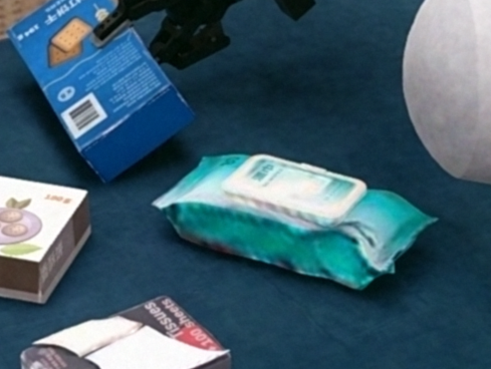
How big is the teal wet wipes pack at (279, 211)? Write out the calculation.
Real size ≈ 20.3 cm
Endpoints: (176, 183), (408, 248)
Size in pixels = √((408 - 176)² + (248 - 183)²) = 241 px
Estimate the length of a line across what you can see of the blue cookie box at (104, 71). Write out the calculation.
Real size ≈ 9.7 cm
Endpoints: (53, 108), (144, 44)
Size in pixels = √((144 - 53)² + (108 - 44)²) = 111 px
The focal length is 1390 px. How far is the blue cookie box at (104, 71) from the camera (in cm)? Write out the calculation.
Distance = focal length · real size / size in pixels = 1390 · 9.7 / 111 = 121.5 cm
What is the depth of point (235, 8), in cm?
149.4
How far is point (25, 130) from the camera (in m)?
1.266
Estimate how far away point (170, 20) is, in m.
1.284
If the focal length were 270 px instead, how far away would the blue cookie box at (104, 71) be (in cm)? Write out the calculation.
Distance = focal length · real size / size in pixels = 270 · 9.7 / 111 = 23.6 cm
